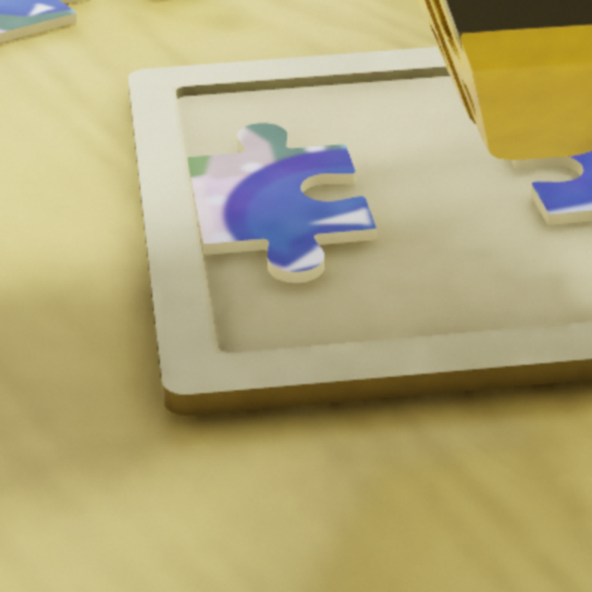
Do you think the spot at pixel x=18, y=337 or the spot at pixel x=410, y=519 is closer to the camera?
I'd say the spot at pixel x=410, y=519.
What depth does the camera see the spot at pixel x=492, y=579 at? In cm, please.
19.7 centimetres.
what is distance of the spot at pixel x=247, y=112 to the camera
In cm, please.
The spot at pixel x=247, y=112 sits about 29.7 centimetres away.
